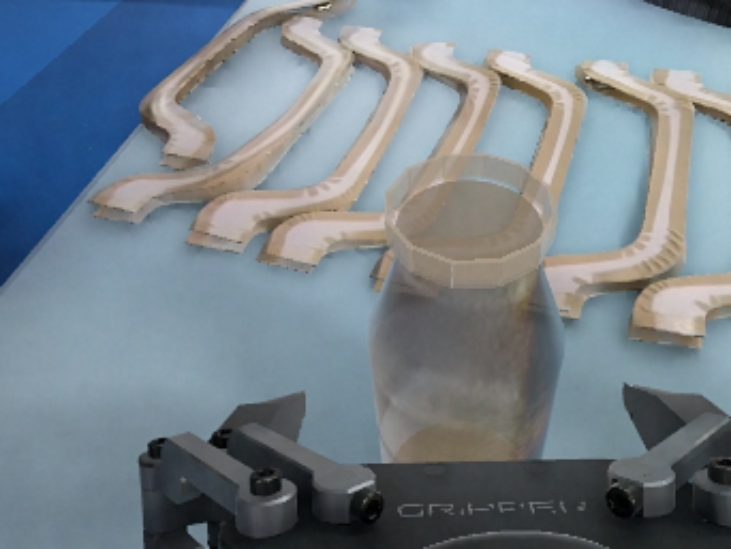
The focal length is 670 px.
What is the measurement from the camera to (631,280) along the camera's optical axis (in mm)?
360

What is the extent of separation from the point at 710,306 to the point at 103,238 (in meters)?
0.351

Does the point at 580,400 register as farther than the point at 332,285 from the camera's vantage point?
No

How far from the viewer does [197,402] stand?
0.336m

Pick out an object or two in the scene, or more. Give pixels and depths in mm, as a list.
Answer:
- translucent bottle (469,372): 189 mm
- bent tan strip (667,255): 362 mm

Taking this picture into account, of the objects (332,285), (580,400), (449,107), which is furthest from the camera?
(449,107)

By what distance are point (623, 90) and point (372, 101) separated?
0.189 m

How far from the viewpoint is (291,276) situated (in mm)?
389

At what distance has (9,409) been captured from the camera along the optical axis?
1.128ft

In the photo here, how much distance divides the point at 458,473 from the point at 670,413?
69 mm

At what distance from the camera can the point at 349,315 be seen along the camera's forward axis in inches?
14.40

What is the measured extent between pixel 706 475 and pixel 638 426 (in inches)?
3.54

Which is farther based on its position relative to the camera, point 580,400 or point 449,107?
point 449,107

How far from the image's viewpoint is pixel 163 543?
15.1 cm

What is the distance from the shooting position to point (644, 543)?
10.5cm

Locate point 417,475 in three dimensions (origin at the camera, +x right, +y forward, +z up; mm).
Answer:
(11, 134, -39)

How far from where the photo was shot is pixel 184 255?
40.9 centimetres

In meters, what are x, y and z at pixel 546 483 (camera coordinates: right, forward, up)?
(0.034, 0.127, -0.039)
